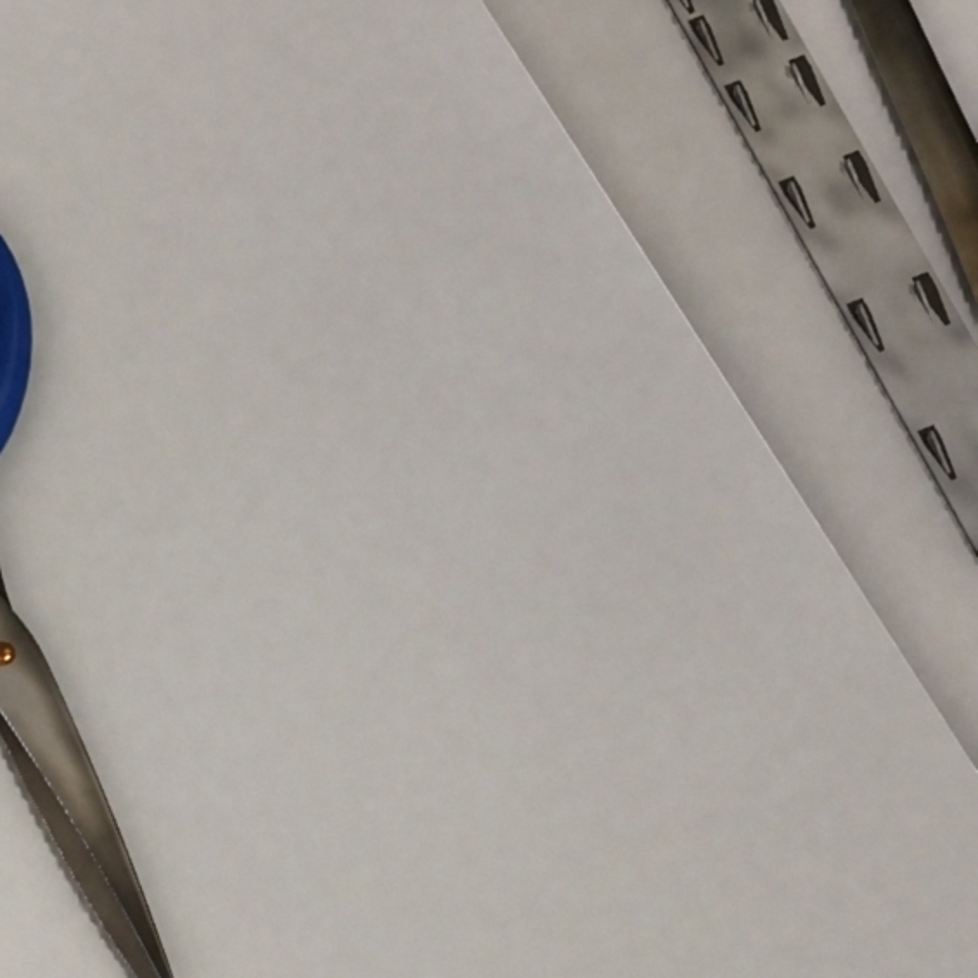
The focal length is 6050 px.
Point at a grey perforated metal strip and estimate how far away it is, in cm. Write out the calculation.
Position in the image: (873, 231)
Edges: (813, 265), (901, 215)
Apparent span = √((901 - 813)² + (265 - 215)²) = 101 px
Physical span ≈ 2.0 cm
Distance from the camera = focal length × physical span / apparent span = 6050 × 2.0 / 101 = 119.8 cm
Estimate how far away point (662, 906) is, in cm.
106.2
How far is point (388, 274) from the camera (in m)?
1.12
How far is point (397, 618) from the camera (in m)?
1.09
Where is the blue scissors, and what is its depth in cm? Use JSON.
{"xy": [0, 632], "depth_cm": 108.9}
